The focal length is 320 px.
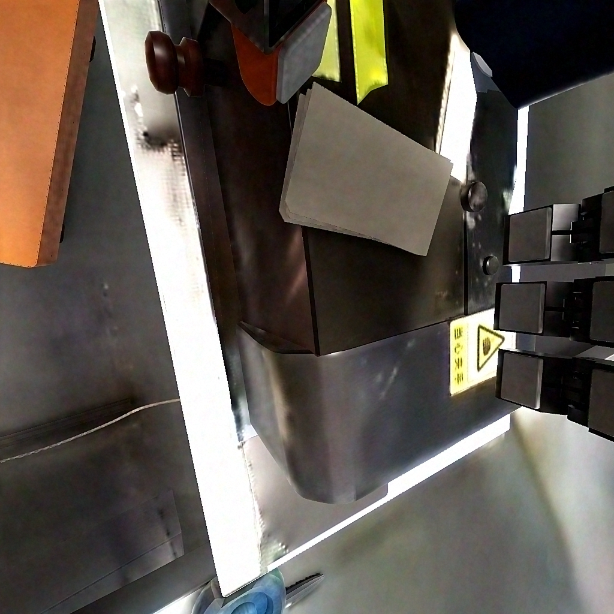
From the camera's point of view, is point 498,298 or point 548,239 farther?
point 498,298

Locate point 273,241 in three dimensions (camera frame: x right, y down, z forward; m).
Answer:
(-0.023, -0.045, 0.218)

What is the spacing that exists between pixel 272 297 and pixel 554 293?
172 millimetres

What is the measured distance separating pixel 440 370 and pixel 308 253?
0.148 metres

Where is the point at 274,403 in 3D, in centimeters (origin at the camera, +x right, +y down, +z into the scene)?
(-2.4, 7.2, 23.6)

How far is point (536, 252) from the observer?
16.6 cm

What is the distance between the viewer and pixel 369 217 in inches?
7.44

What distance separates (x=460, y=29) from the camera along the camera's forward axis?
0.210 metres

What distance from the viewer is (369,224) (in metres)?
0.190

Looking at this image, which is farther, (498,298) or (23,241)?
(23,241)

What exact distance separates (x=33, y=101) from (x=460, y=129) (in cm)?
67.2

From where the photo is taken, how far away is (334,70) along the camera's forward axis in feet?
0.568

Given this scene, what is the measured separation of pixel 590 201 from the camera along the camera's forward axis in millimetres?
151

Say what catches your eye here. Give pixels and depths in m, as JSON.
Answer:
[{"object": "reddish-brown knob", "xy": [162, 58], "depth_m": 0.199}]

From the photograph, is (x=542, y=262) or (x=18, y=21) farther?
(x=18, y=21)

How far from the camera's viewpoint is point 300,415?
0.717 feet

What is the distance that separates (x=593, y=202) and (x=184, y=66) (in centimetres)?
25.0

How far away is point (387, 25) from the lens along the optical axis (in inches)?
7.27
